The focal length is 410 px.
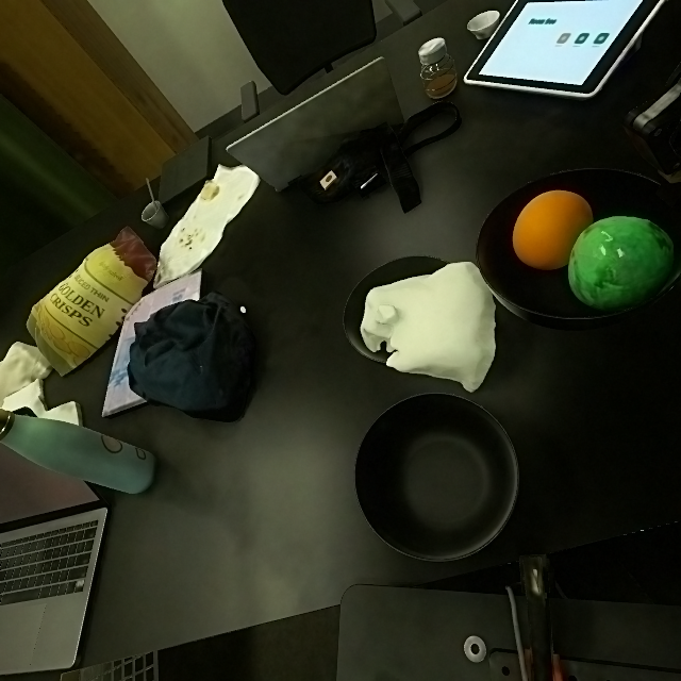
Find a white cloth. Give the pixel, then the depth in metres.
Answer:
(461, 325), 0.479 metres

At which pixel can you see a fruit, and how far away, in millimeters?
(543, 244), 388 millimeters

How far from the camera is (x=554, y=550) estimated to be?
40.5 cm

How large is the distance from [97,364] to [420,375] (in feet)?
2.387

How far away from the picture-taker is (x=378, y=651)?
40.7 centimetres

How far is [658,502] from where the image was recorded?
0.389m

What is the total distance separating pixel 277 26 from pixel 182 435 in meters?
1.481

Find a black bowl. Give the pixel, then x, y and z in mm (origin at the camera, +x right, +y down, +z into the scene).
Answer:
(411, 485), at (83, 171, 488)

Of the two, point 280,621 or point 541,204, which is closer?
point 541,204

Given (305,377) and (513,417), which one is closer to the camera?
(513,417)

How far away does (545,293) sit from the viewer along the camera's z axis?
0.426 m

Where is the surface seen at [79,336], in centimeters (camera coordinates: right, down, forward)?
(-56.2, -0.8, 89.2)

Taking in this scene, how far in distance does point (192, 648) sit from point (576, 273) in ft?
4.877

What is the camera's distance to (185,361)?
2.124 ft

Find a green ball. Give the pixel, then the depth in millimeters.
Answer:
(637, 252), 328 millimeters

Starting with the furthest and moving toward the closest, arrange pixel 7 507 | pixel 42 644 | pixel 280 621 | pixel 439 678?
pixel 280 621
pixel 7 507
pixel 42 644
pixel 439 678

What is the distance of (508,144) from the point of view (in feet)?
2.309

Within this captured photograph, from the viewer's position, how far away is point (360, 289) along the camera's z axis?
0.606 meters

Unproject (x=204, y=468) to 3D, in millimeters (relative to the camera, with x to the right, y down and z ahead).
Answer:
(-209, 198, 638)

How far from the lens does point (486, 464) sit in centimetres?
46.2

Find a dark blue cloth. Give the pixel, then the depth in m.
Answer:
[194,363], 0.653 m

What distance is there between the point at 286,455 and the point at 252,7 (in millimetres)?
1546

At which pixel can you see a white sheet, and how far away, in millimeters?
(213, 216), 1003 millimeters
